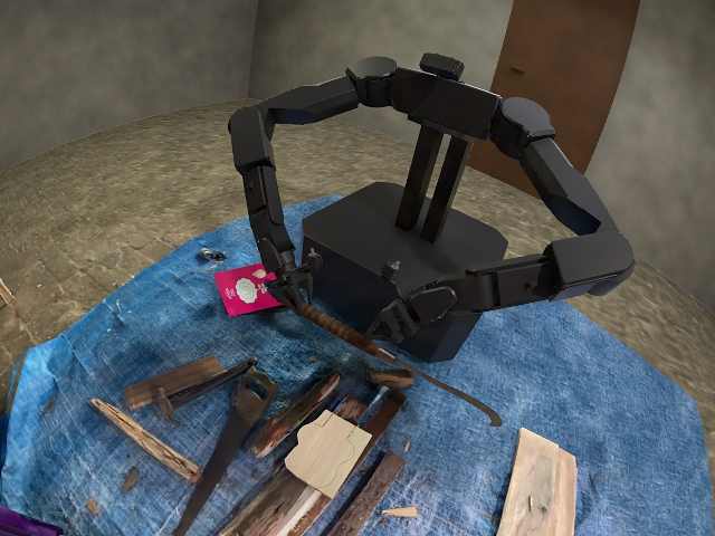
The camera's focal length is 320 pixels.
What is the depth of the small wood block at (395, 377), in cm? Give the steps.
True size ≈ 11.9 cm
Edges: (370, 372), (414, 381)
Size in pixels = √((414 − 370)² + (381 − 372)²) = 45 px
Depth = focal length × true size ÷ size in pixels = 320 × 11.9 ÷ 45 = 84.6 cm
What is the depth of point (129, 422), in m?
0.563
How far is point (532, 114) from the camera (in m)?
0.568
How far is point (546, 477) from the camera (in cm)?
61.5
